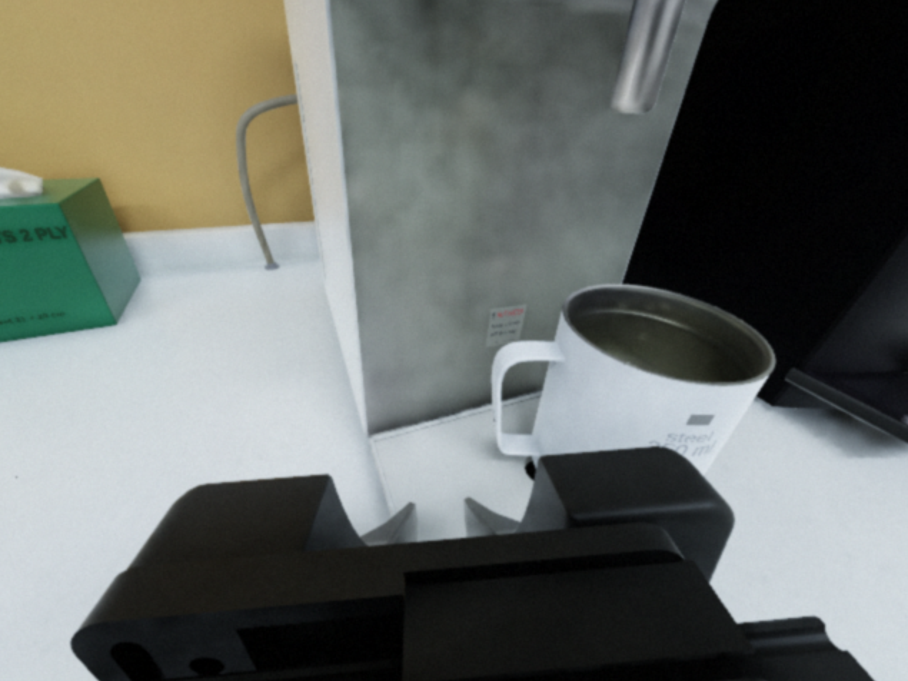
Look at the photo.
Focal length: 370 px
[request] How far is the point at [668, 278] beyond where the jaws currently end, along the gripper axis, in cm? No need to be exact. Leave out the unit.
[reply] 23
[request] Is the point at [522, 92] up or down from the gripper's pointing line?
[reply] up
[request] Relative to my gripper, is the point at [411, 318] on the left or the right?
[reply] left
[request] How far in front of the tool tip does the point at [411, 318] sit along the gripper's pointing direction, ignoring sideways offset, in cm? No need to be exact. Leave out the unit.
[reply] 8
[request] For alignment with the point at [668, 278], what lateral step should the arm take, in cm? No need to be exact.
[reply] right 24
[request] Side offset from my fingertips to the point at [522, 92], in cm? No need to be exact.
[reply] right 4
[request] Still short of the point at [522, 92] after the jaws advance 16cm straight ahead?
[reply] No
